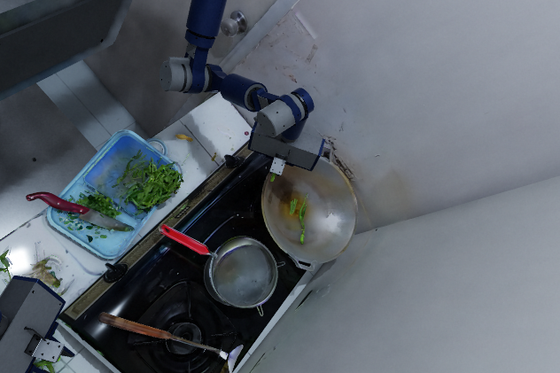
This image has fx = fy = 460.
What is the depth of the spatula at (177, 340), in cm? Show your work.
Physical size: about 28.3 cm
Edges: (98, 316), (226, 356)
Size in pixels = sqrt((226 - 98)^2 + (356 - 316)^2) = 134 px
Distance from the camera = focal length * physical size / size in pixels = 460 * 28.3 / 134 = 97.1 cm
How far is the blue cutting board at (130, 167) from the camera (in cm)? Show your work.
Physical size: about 16.2 cm
Edges: (111, 199), (144, 146)
Size in pixels = sqrt((144 - 111)^2 + (199 - 146)^2) = 62 px
Distance from the camera = focal length * physical size / size in pixels = 460 * 16.2 / 62 = 120.2 cm
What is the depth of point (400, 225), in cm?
129.7
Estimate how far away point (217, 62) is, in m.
1.497
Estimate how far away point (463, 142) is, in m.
1.034
